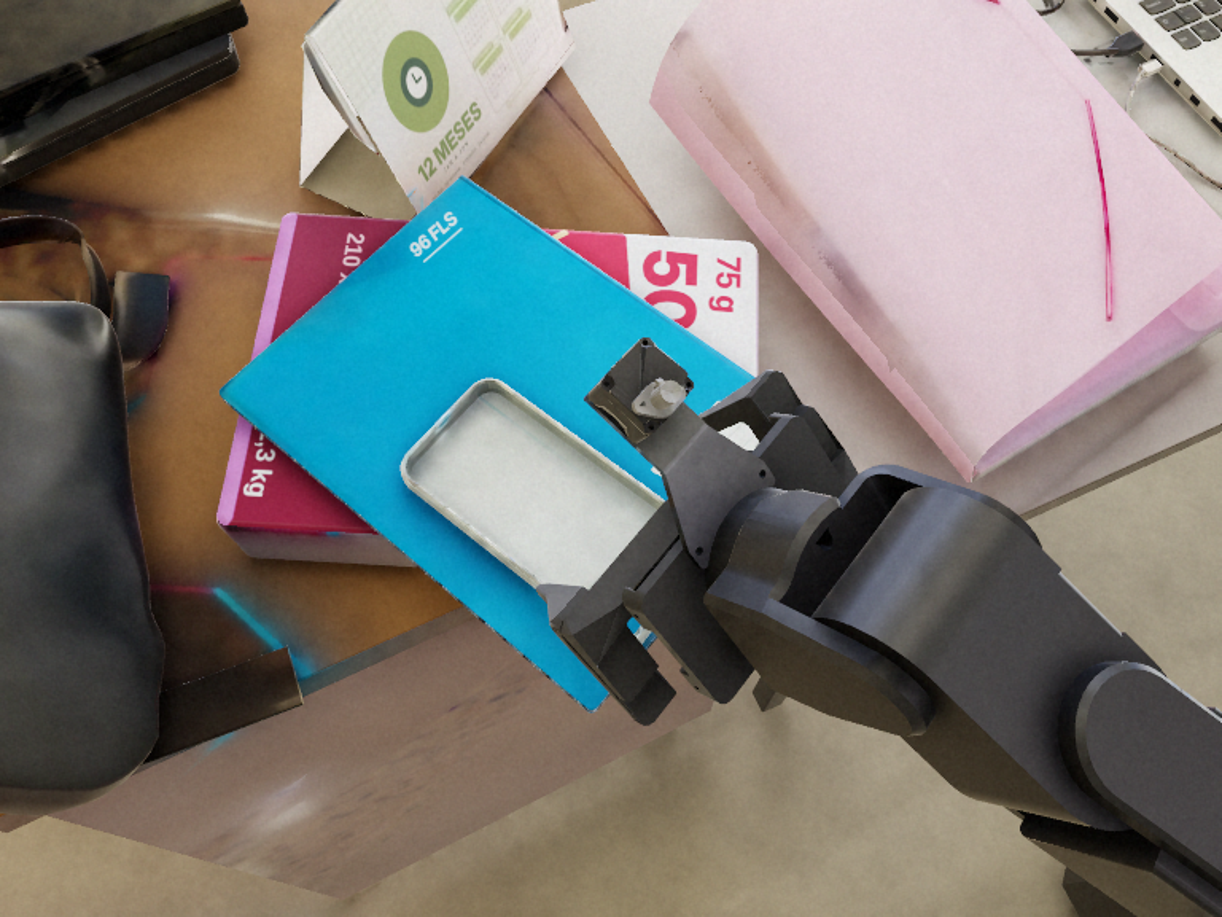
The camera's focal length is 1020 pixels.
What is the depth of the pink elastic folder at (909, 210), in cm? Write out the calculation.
Real size ≈ 22.3 cm
Edge pixels: (809, 297), (1081, 63)
Size in the image = sqrt((1081 - 809)^2 + (297 - 63)^2) = 359 px
Distance = focal length * real size / size in the image = 1020 * 22.3 / 359 = 63.4 cm
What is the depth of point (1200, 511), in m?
1.423
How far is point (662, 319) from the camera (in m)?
0.595
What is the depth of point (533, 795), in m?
1.177
